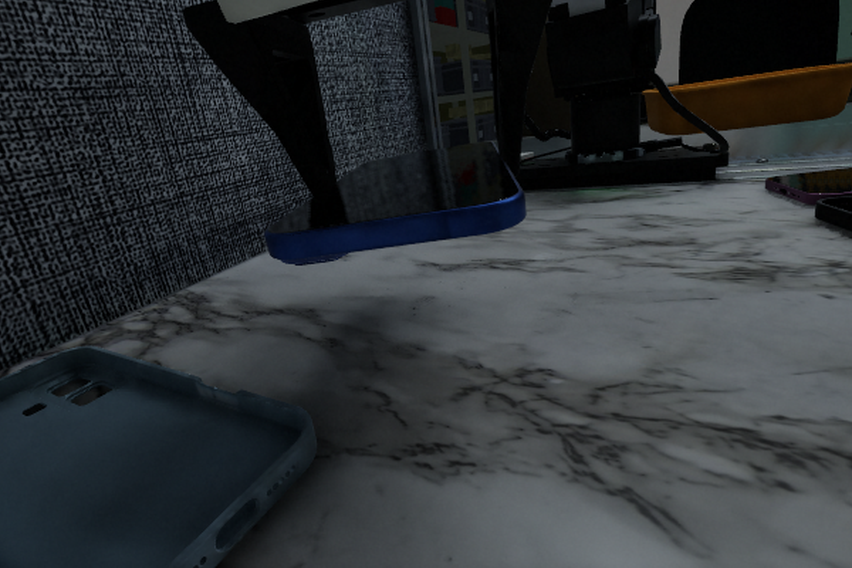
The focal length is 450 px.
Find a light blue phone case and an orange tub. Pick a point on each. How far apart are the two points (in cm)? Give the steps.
Light blue phone case: pixel (127, 476), depth ≈ 13.6 cm
Orange tub: pixel (817, 93), depth ≈ 59.4 cm
Offset across the image ≈ 68.6 cm
Depth offset = 59.4 - 13.6 = 45.8 cm
Distance = √(offset across the image² + depth offset²) = √(68.6² + 45.8²) = 82.5 cm
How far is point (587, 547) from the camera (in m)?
0.097
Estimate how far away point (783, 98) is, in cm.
60.6
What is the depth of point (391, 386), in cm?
16.5
